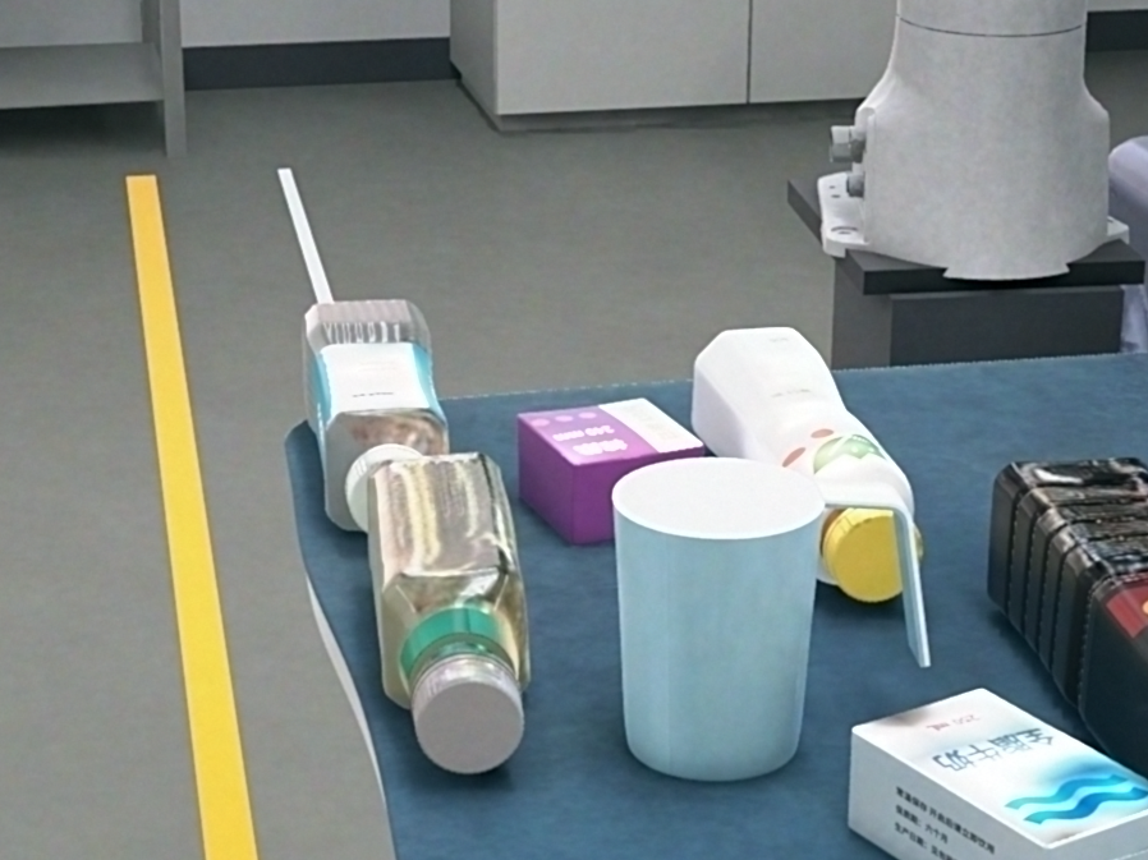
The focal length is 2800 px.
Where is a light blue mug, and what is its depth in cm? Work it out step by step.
Pixel: (729, 624)
Endpoints: (765, 464), (780, 766)
Size in pixels = √((780 - 765)² + (766 - 464)²) = 302 px
Actual size ≈ 11.5 cm
Distance = focal length × actual size / size in pixels = 2800 × 11.5 / 302 = 106.6 cm
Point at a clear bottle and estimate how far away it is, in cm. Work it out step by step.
Pixel: (449, 562)
Endpoints: (374, 592), (521, 576)
Size in pixels = √((521 - 374)² + (592 - 576)²) = 148 px
Actual size ≈ 6.1 cm
Distance = focal length × actual size / size in pixels = 2800 × 6.1 / 148 = 115.4 cm
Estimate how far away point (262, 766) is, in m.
2.63
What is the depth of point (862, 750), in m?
1.00
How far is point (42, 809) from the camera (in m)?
2.54
